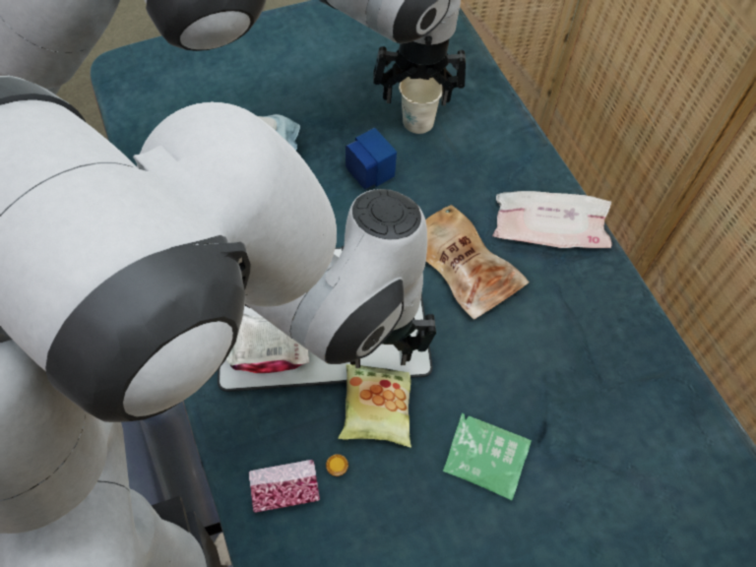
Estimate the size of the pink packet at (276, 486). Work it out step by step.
Real size: about 8.7 cm
Edge pixels: (251, 491), (316, 479)
Size in the image = sqrt((316 - 251)^2 + (491 - 479)^2) = 66 px
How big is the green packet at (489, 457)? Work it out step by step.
Real size: about 9.9 cm
Edge pixels: (451, 443), (521, 470)
Size in the image = sqrt((521 - 451)^2 + (470 - 443)^2) = 75 px
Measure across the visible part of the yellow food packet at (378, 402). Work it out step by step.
Real size: about 10.2 cm
Edge pixels: (375, 438), (382, 368)
Size in the image = sqrt((382 - 375)^2 + (438 - 368)^2) = 70 px
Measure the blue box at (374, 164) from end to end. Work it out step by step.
Real size: about 8.5 cm
Edge pixels: (355, 140), (387, 180)
Size in the image = sqrt((387 - 355)^2 + (180 - 140)^2) = 51 px
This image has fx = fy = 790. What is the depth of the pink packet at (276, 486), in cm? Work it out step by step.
Distance from the camera = focal length * real size / size in the image = 790 * 8.7 / 66 = 104.1 cm
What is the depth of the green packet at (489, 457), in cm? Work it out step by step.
Distance from the camera = focal length * real size / size in the image = 790 * 9.9 / 75 = 104.3 cm
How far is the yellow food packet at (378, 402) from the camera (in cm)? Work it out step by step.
Distance from the camera = focal length * real size / size in the image = 790 * 10.2 / 70 = 115.1 cm
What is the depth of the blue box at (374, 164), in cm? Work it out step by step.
Distance from the camera = focal length * real size / size in the image = 790 * 8.5 / 51 = 131.7 cm
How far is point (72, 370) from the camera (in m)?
0.37
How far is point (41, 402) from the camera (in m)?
0.44
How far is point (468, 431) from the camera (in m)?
1.08
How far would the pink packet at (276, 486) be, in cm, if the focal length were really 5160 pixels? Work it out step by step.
Distance from the camera = focal length * real size / size in the image = 5160 * 8.7 / 66 = 680.2 cm
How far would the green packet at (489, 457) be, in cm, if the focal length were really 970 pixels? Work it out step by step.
Distance from the camera = focal length * real size / size in the image = 970 * 9.9 / 75 = 128.0 cm
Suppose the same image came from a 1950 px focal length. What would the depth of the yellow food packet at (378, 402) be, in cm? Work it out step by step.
Distance from the camera = focal length * real size / size in the image = 1950 * 10.2 / 70 = 284.1 cm
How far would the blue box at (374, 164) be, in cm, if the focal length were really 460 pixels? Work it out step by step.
Distance from the camera = focal length * real size / size in the image = 460 * 8.5 / 51 = 76.7 cm
